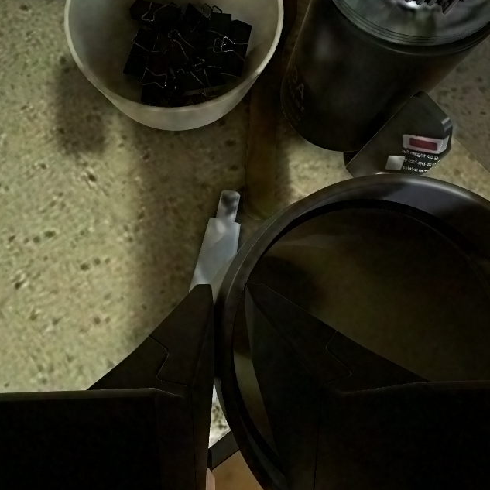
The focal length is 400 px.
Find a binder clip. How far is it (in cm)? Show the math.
Pixel: (205, 84)
Edges: (198, 70), (203, 97)
Span in the image = sqrt((203 - 198)^2 + (97 - 70)^2) = 27 px
Real span ≈ 2.2 cm
Depth = focal length * real span / span in the image = 400 * 2.2 / 27 = 32.6 cm
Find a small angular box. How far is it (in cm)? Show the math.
Pixel: (419, 138)
Edges: (382, 127), (426, 171)
Span in the image = sqrt((426 - 382)^2 + (171 - 127)^2) = 62 px
Real span ≈ 4.0 cm
Depth = focal length * real span / span in the image = 400 * 4.0 / 62 = 25.8 cm
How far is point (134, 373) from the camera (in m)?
0.06
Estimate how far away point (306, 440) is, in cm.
6.6
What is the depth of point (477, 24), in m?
0.21
